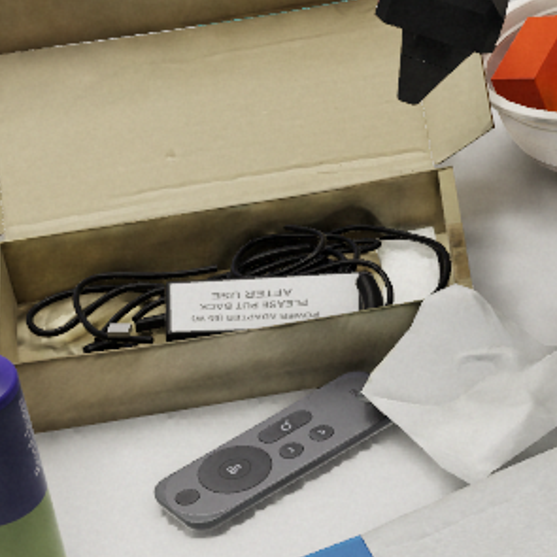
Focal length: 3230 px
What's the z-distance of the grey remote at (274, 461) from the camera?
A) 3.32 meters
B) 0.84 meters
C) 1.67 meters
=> C)
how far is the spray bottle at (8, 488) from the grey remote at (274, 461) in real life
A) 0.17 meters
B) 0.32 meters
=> A)
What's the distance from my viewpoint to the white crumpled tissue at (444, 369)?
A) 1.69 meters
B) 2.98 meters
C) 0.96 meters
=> A)
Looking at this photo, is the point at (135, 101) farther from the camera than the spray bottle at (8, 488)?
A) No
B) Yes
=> B)
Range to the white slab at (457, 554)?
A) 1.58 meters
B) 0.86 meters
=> A)
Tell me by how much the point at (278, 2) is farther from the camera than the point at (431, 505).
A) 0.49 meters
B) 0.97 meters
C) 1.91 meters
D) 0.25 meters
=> D)
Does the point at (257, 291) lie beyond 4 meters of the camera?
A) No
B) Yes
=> A)
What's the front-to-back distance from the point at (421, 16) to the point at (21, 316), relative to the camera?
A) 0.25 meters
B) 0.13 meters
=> A)
